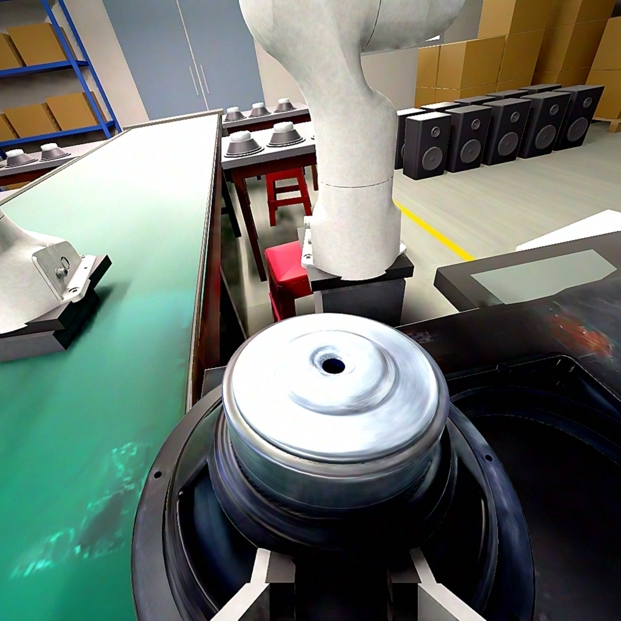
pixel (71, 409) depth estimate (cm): 40
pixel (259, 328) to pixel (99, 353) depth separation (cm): 107
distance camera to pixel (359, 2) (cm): 29
